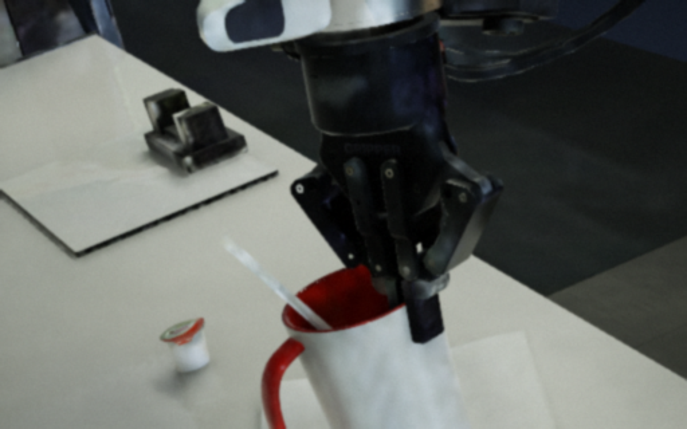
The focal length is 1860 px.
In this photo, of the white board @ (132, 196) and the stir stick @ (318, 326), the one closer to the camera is the stir stick.
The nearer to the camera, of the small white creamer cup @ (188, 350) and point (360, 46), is point (360, 46).
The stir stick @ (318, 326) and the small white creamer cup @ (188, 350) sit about 27 centimeters from each other.
